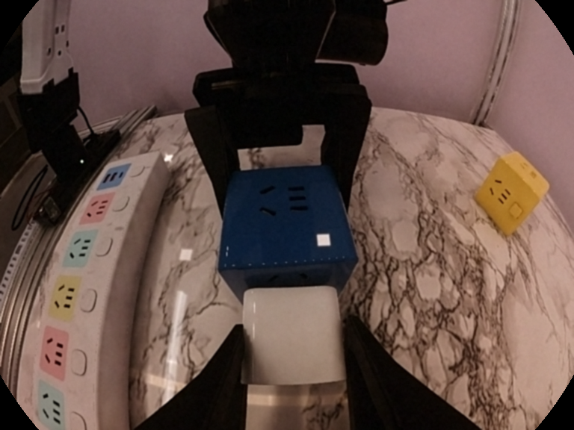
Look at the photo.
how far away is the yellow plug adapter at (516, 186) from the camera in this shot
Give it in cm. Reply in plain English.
13.0 centimeters or so.
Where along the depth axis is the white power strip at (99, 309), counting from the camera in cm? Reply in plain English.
9.5 centimeters from the camera.
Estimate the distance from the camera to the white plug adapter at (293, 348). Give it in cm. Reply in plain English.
7.7 centimeters from the camera.
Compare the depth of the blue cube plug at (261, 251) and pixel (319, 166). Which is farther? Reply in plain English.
I think pixel (319, 166).
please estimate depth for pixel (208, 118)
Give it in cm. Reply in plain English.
Close to 10.8 centimeters.
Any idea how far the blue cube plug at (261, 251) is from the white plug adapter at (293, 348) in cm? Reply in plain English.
Just about 4.1 centimeters.
